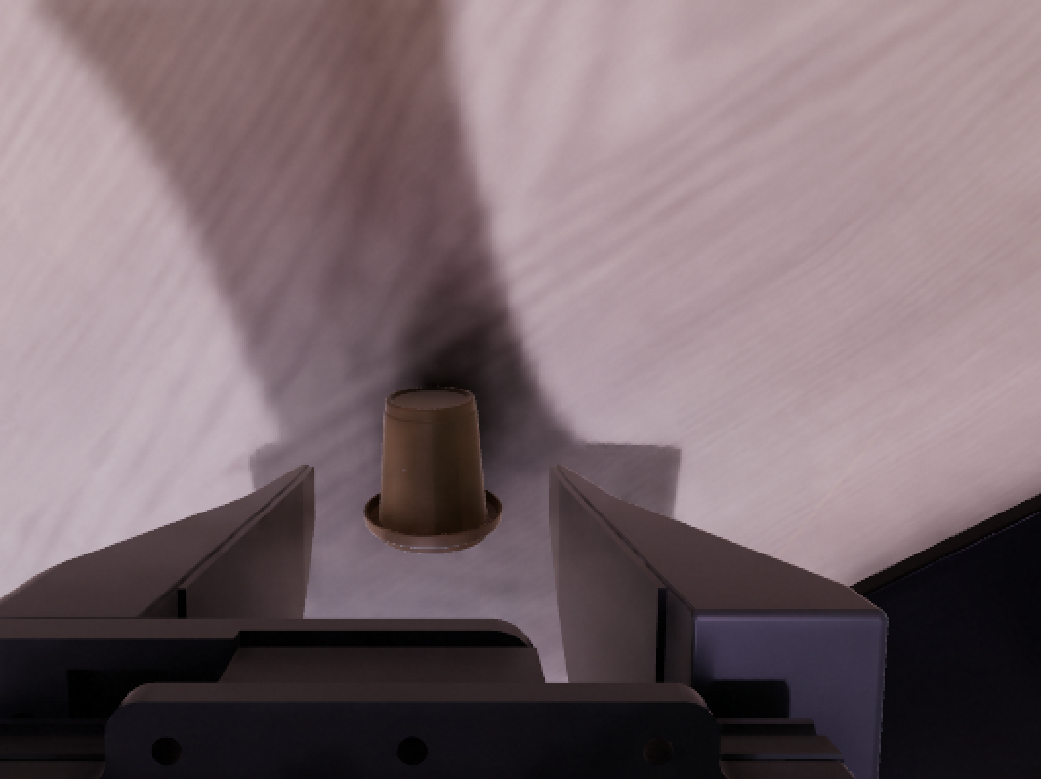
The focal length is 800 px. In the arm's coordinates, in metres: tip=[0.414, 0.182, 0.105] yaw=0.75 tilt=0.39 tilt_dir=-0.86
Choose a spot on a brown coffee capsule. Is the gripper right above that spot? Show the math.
Brown coffee capsule: at (450, 494)
Going straight down, the gripper lands at: (433, 473)
Offset right in the image ≈ 0.004 m
Offset up in the image ≈ -0.005 m
Image right, in the arm's axes = (cos(yaw), sin(yaw)) = (cos(0.75), sin(0.75)) = (0.732, 0.682)
Image up, in the arm's axes = (-sin(yaw), cos(yaw)) = (-0.682, 0.732)
Move = offset right * image right + offset up * image up = 0.004 * (0.732, 0.682) + (-0.005) * (-0.682, 0.732) = (0.006, -0.001) m
New position = tip + move = (0.414, 0.182) + (0.006, -0.001) = (0.420, 0.181) m
Length of the move = sqrt(0.006^2 + (-0.001)^2) = 0.006 m
Lined up (within 0.02 m)? 0.006 < 0.02, so yes
